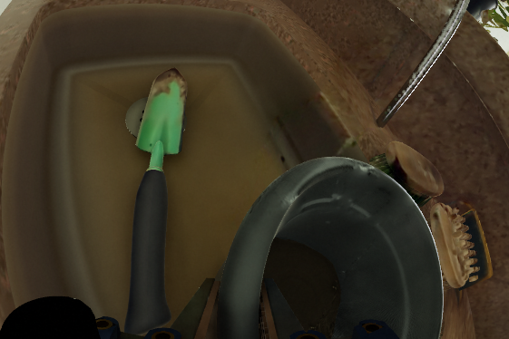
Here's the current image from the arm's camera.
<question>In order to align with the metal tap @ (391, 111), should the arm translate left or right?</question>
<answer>Right.</answer>
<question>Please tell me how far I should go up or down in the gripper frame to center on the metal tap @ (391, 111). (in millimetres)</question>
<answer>160 mm up.</answer>
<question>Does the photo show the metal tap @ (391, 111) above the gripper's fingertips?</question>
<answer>Yes.</answer>
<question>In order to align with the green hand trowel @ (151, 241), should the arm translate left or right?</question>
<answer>Left.</answer>
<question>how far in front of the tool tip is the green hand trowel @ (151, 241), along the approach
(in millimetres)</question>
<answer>78 mm.</answer>
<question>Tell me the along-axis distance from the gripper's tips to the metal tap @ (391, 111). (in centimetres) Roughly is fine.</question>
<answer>14 cm.</answer>
